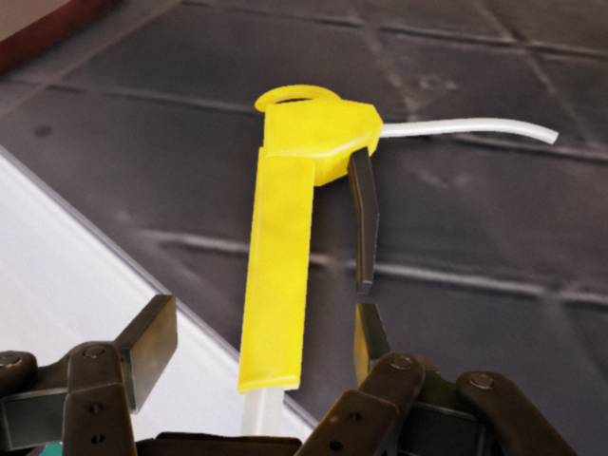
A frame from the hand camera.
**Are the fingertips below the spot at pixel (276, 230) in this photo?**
Yes.

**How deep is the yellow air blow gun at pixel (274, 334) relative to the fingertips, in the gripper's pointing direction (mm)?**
6 mm.

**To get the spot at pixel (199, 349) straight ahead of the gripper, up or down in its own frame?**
Down.

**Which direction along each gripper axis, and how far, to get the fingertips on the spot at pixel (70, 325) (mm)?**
123 mm to the left, 45 mm down and 77 mm forward.

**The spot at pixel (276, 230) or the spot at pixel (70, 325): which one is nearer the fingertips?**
The spot at pixel (276, 230).

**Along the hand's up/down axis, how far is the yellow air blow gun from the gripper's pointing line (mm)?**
10 mm down.

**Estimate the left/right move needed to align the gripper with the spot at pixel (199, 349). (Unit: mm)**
39 mm to the left.

